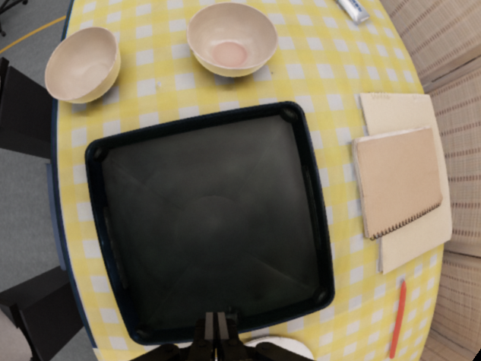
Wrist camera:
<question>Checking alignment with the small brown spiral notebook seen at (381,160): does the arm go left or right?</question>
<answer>It's right for the small brown spiral notebook seen at (381,160).</answer>
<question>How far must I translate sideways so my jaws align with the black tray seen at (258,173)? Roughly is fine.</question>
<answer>Should be 6 centimeters right.</answer>
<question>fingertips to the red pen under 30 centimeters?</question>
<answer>no</answer>
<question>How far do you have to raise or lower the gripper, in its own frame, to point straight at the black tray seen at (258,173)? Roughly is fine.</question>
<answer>In gripper coordinates, the vertical correction needed to align with the black tray seen at (258,173) is 12 centimeters up.</answer>
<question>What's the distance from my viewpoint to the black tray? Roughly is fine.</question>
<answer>Roughly 28 centimeters.</answer>
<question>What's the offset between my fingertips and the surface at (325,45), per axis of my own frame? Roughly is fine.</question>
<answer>The fingertips need to go 19 centimeters right, 34 centimeters up and 14 centimeters forward.</answer>
